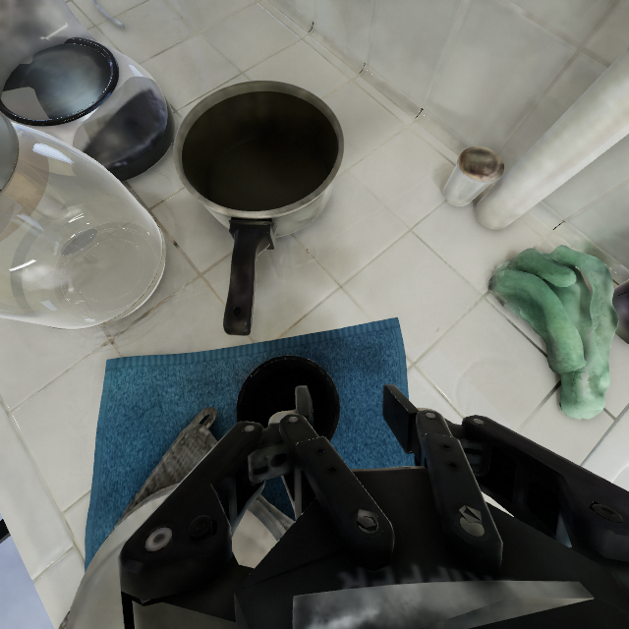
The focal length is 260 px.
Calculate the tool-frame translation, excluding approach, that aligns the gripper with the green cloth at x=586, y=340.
The sideways and vertical offset from the gripper's axis to the green cloth at x=586, y=340 is 249 mm to the right and 17 mm up.

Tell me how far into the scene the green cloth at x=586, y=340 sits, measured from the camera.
Around 248 mm.

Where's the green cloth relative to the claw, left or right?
I'd say right.

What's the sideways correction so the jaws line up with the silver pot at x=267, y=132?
Roughly 68 mm to the left for the silver pot at x=267, y=132.

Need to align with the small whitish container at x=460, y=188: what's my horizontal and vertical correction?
You'd go 152 mm to the right and 178 mm up.

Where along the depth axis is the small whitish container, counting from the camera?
286 mm or so.

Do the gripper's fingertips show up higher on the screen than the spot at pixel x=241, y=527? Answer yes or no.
Yes.

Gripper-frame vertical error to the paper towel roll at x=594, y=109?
For the arm to point straight at the paper towel roll at x=594, y=109, its up/down shift in the end effector's frame is 194 mm up.

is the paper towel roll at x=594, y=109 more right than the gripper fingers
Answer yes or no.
yes

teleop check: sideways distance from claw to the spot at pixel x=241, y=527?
Just about 69 mm to the left.

